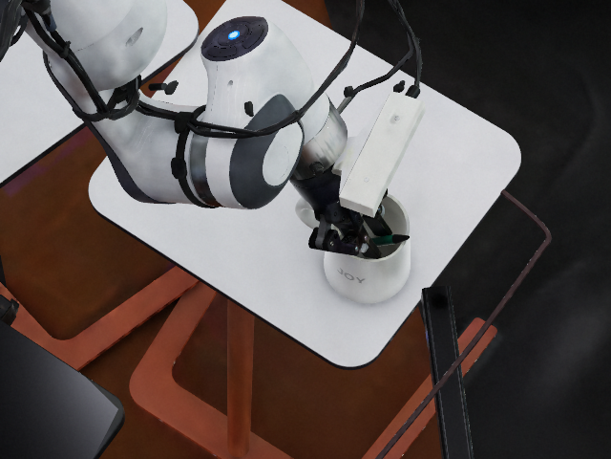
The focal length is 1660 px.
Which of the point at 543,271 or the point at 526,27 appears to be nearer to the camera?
the point at 543,271

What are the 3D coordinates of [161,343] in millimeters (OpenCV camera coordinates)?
(-218, 173, 2523)

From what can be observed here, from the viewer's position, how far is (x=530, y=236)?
8.547 feet

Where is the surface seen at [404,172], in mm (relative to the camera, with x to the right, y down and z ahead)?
(116, -67, 1949)

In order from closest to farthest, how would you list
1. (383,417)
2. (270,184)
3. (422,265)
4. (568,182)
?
(270,184) → (422,265) → (383,417) → (568,182)

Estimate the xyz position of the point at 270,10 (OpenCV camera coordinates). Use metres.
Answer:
(-0.043, -0.269, 2.043)

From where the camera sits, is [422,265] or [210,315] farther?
[210,315]

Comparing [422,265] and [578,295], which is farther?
[578,295]

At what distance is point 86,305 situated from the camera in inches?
100.81

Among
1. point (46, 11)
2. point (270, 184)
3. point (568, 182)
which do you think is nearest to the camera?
point (46, 11)

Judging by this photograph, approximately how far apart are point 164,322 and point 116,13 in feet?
4.039

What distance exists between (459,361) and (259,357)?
55.72 inches

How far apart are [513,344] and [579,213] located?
248 millimetres

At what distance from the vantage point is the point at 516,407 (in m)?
2.487

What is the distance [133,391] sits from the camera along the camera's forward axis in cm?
249.1

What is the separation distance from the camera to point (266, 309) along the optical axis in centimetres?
187.9

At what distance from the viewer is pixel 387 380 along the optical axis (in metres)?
2.506

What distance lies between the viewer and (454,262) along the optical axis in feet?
8.489

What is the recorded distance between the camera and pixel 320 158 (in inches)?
65.05

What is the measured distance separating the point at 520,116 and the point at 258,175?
1.227 meters

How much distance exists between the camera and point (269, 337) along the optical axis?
2536 millimetres

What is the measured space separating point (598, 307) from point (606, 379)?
117mm

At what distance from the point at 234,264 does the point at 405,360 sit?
0.677 meters
